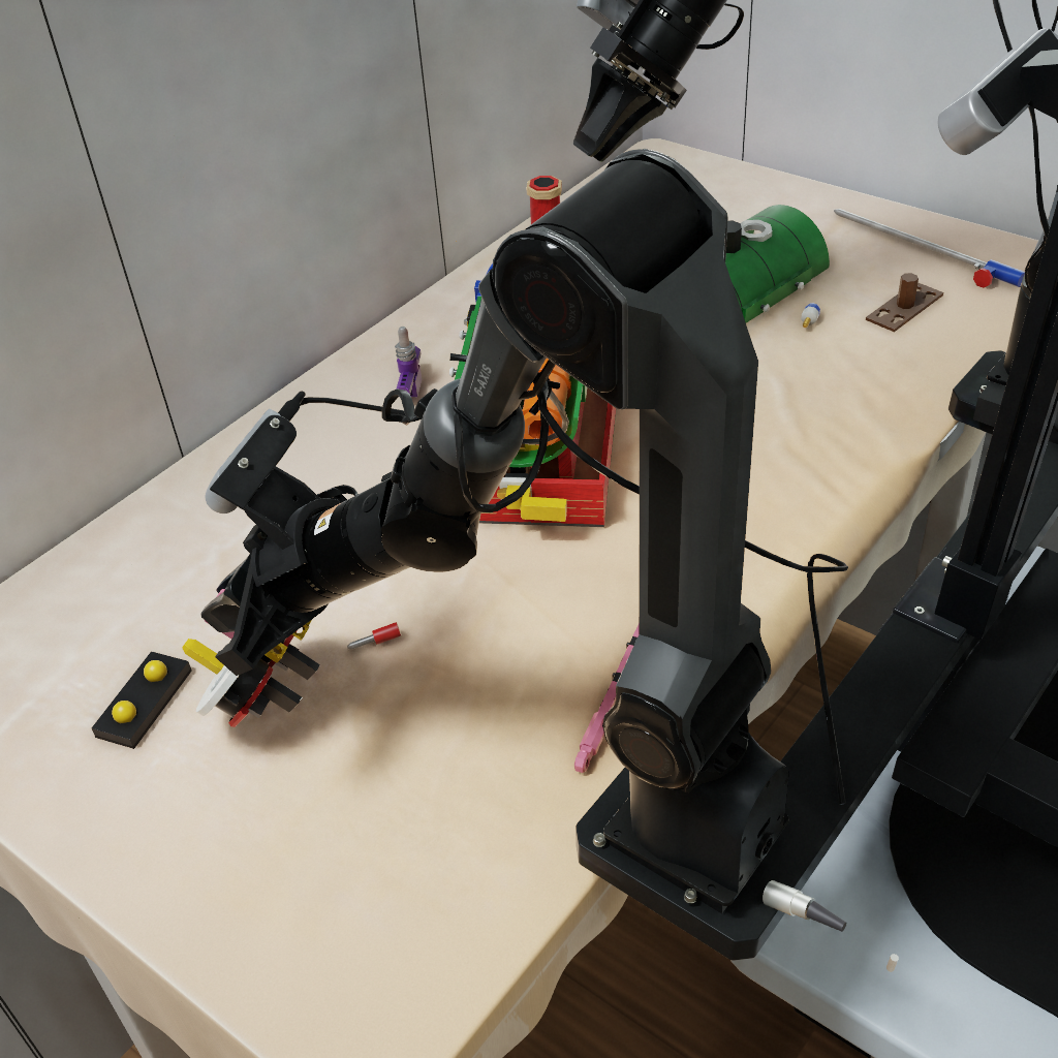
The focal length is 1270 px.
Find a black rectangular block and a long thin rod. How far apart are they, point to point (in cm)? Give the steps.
Black rectangular block: pixel (147, 696), depth ≈ 99.8 cm
Long thin rod: pixel (1008, 277), depth ≈ 137.6 cm
Offset across the image ≈ 91.6 cm
Depth offset = 137.6 - 99.8 = 37.8 cm
Distance = √(offset across the image² + depth offset²) = √(91.6² + 37.8²) = 99.1 cm
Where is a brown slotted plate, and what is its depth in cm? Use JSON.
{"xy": [912, 300], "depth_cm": 134.9}
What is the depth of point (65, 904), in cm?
89.7
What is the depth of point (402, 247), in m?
1.403
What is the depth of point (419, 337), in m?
1.377
